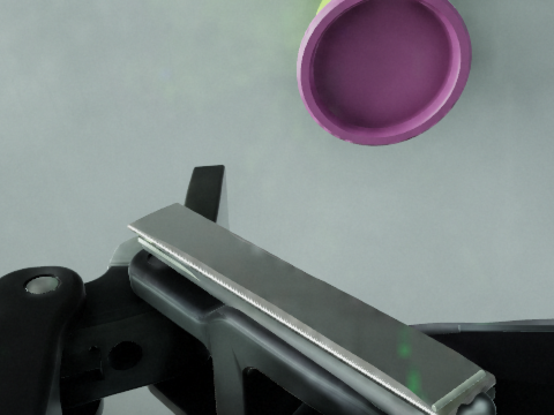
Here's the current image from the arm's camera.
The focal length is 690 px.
Query: Nearer to camera: point (444, 85), or point (79, 142)?
Result: point (444, 85)
Query: Find the distance between point (79, 142) and point (200, 0).
Result: 7.1 centimeters
Query: Depth reading at point (186, 146)?
Result: 26.5 centimeters
Query: Depth estimate for point (111, 108), please.
Result: 25.7 centimeters
